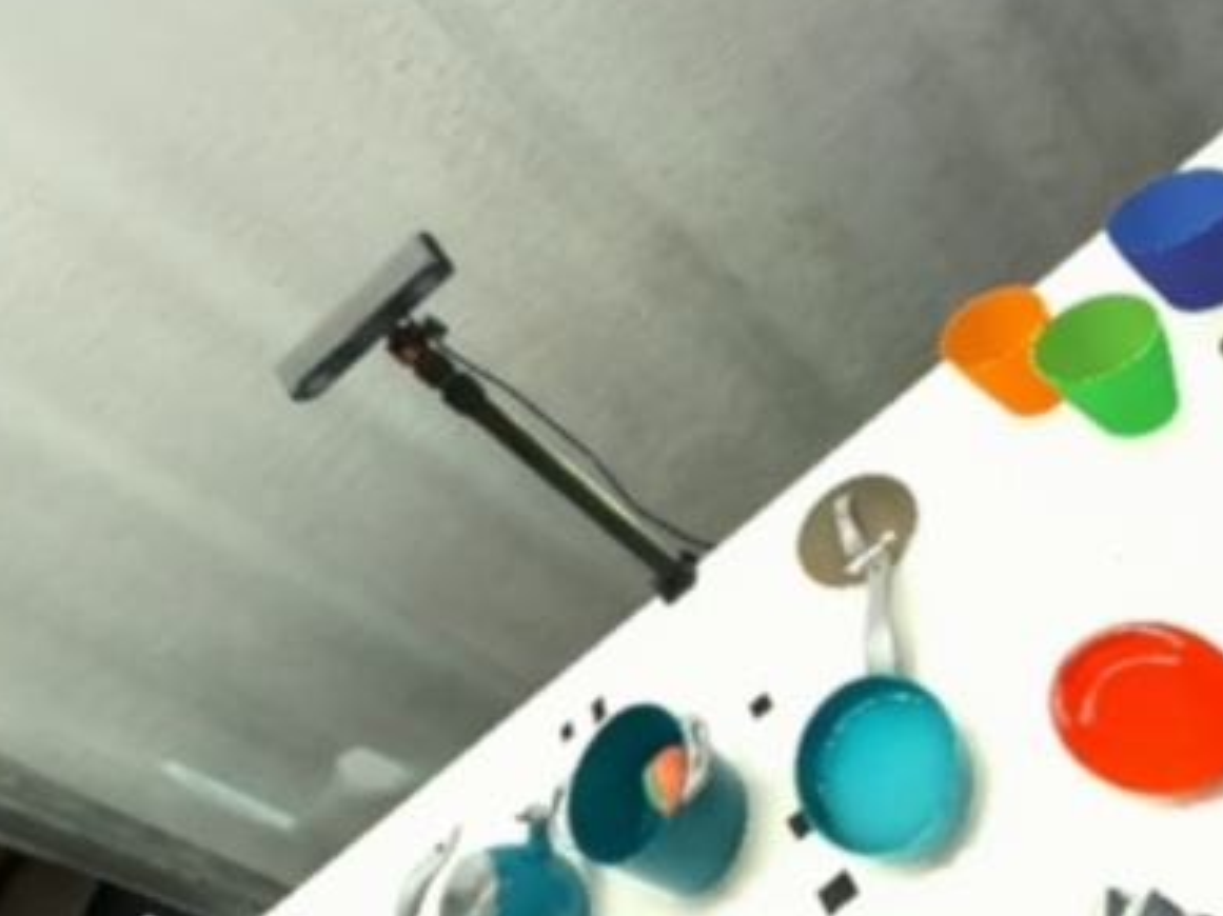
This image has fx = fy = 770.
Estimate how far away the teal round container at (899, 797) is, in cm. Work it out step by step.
Real span: about 10.0 cm
Edges: (797, 751), (932, 693)
Apparent span = sqrt((932 - 797)^2 + (751 - 693)^2) = 147 px
Depth = focal length * real span / apparent span = 770 * 10.0 / 147 = 52.4 cm
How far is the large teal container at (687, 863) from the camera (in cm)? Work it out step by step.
Real span: about 13.3 cm
Edges: (580, 758), (745, 835)
Apparent span = sqrt((745 - 580)^2 + (835 - 758)^2) = 182 px
Depth = focal length * real span / apparent span = 770 * 13.3 / 182 = 56.3 cm
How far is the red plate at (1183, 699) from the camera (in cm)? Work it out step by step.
Real span: about 9.4 cm
Edges: (1150, 622), (1150, 795)
Apparent span = 795 - 622 = 173 px
Depth = focal length * real span / apparent span = 770 * 9.4 / 173 = 41.8 cm
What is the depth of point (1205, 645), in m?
0.410
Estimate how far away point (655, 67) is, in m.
0.930
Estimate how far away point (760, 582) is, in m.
0.690
